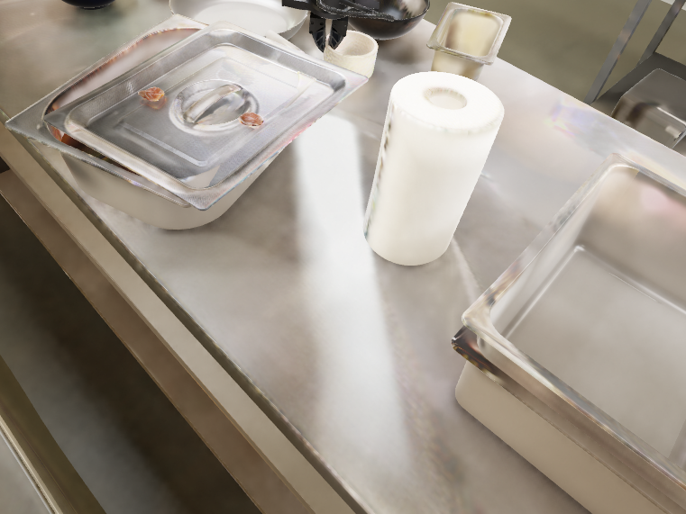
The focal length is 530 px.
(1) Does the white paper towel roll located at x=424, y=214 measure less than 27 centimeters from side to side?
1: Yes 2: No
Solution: 1: Yes
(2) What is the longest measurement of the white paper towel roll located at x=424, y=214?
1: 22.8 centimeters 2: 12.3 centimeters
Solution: 1: 22.8 centimeters
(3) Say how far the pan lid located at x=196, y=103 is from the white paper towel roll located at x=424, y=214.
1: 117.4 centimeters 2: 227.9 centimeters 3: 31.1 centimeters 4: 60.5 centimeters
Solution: 3: 31.1 centimeters
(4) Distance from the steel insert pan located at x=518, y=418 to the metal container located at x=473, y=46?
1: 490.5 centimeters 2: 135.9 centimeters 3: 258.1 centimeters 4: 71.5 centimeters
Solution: 4: 71.5 centimeters
